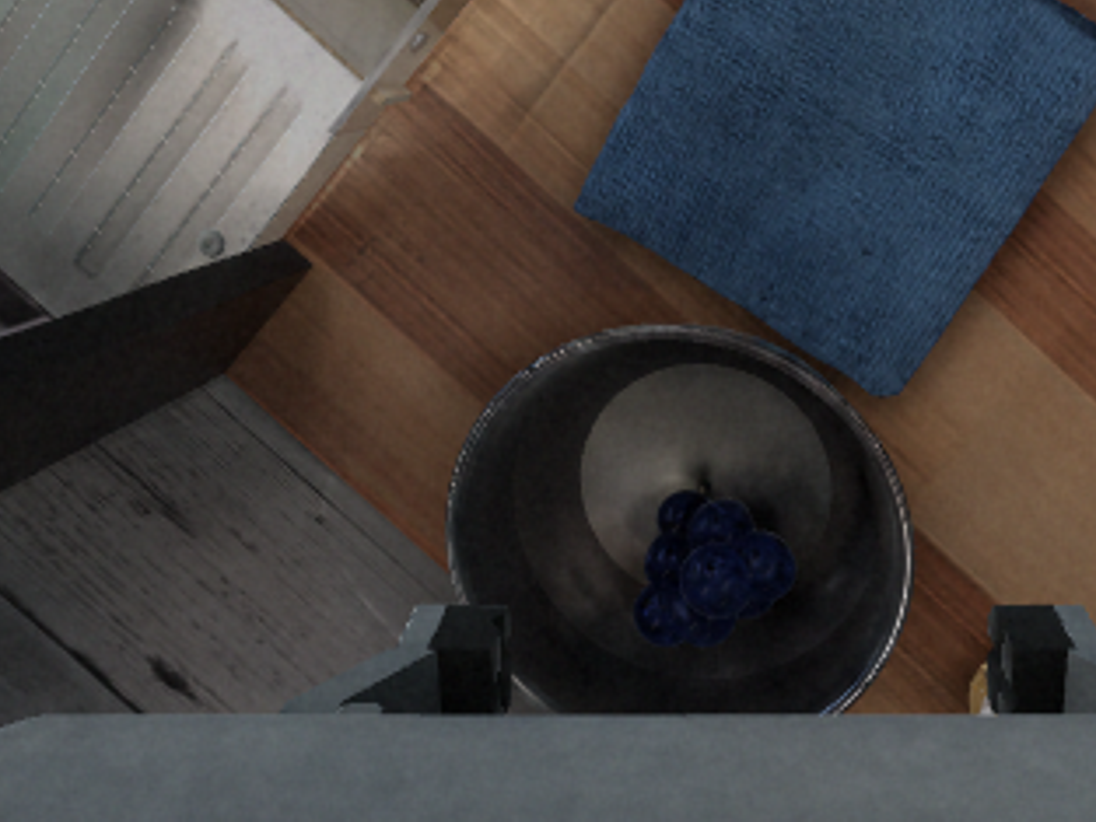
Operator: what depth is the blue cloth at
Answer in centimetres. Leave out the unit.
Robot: 33.4
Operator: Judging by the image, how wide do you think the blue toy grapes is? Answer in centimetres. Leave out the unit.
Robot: 4.0
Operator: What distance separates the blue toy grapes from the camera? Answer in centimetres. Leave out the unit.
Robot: 33.4
